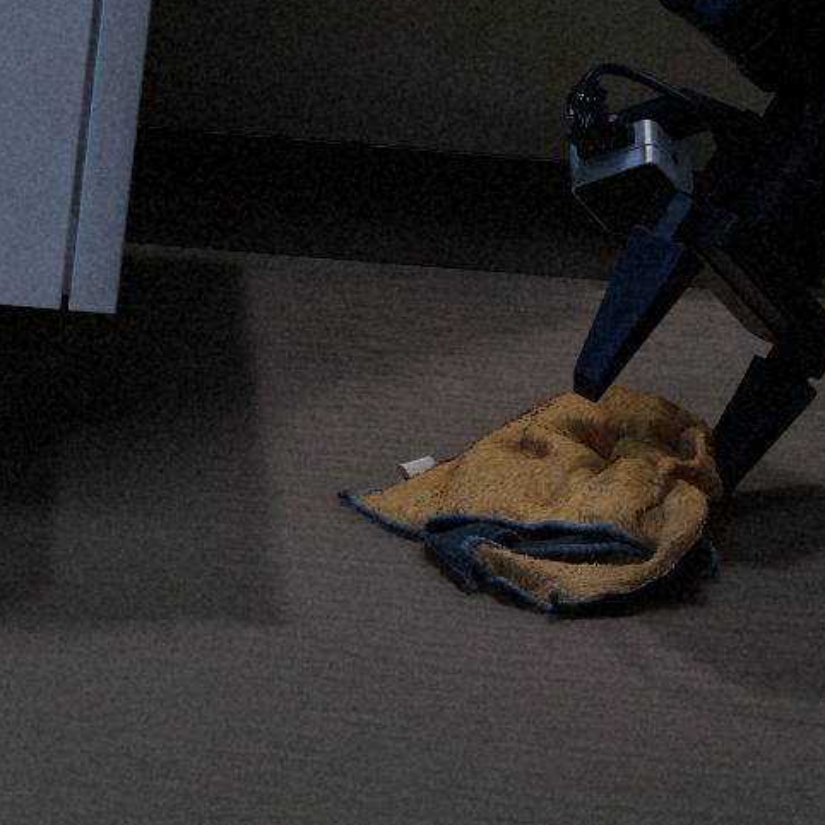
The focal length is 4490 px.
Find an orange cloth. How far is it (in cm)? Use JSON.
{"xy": [572, 502], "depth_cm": 178.8}
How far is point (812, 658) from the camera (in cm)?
175.2
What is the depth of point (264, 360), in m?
1.994
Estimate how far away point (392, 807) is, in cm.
157.4
